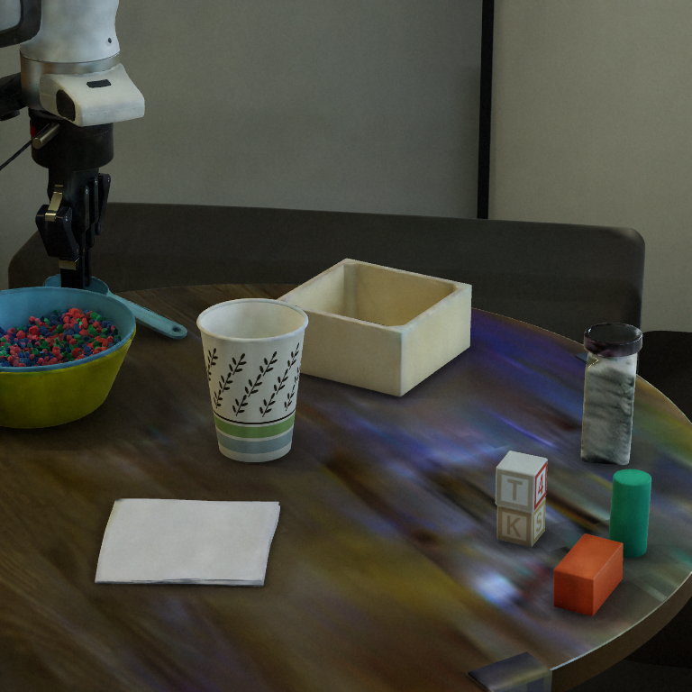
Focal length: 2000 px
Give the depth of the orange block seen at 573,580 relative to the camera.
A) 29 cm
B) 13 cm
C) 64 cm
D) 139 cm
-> D)
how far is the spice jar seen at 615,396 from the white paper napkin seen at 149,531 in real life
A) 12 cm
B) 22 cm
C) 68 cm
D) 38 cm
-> D)
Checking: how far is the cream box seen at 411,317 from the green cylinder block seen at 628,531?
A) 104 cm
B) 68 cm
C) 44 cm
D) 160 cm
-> C)
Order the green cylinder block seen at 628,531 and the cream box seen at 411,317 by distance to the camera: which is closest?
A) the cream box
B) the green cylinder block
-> B)
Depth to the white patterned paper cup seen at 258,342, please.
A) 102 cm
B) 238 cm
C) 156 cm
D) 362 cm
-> C)
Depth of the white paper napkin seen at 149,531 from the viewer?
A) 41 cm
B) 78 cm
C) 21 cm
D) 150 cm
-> D)
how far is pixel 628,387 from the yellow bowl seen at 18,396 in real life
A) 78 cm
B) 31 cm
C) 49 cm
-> C)
